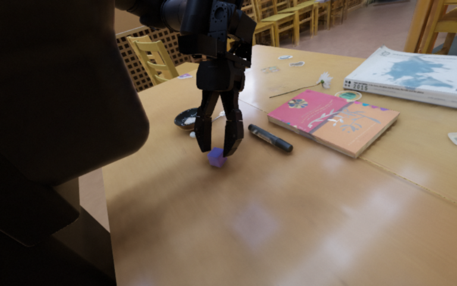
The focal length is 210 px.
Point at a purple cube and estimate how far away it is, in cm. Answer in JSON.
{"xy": [213, 154], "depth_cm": 43.5}
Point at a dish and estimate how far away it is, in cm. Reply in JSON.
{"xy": [178, 121], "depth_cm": 60.2}
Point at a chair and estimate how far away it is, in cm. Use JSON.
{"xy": [150, 68], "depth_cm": 154.9}
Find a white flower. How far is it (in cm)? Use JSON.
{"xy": [326, 83], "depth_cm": 60.5}
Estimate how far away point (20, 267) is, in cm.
25.5
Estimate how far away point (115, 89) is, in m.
0.219
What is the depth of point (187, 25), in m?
0.416
